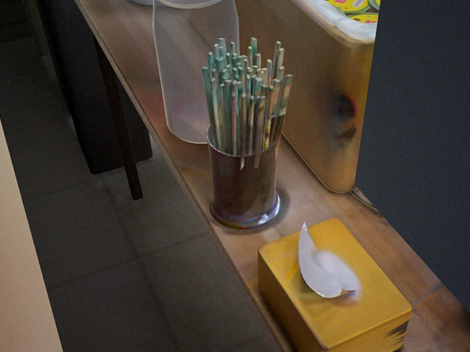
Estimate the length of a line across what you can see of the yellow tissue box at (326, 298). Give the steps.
Physical size ≈ 12.5 cm
Edges: (282, 326), (378, 266)
Size in the image = √((378 − 282)² + (326 − 266)²) = 113 px
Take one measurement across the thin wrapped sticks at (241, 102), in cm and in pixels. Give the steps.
Physical size ≈ 10.0 cm
Edges: (207, 108), (289, 95)
Size in the image = √((289 − 207)² + (108 − 95)²) = 83 px
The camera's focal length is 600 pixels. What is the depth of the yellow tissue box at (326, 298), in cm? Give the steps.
Distance from the camera = focal length × physical size / size in the image = 600 × 12.5 / 113 = 66.4 cm
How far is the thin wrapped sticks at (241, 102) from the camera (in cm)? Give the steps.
Distance from the camera = focal length × physical size / size in the image = 600 × 10.0 / 83 = 72.3 cm
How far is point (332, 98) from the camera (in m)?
0.737
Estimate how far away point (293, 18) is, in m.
0.764
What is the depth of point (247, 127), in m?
0.698
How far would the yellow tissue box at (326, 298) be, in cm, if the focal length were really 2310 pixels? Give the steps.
Distance from the camera = focal length × physical size / size in the image = 2310 × 12.5 / 113 = 255.5 cm
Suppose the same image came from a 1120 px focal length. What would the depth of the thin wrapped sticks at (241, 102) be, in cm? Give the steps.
Distance from the camera = focal length × physical size / size in the image = 1120 × 10.0 / 83 = 134.9 cm
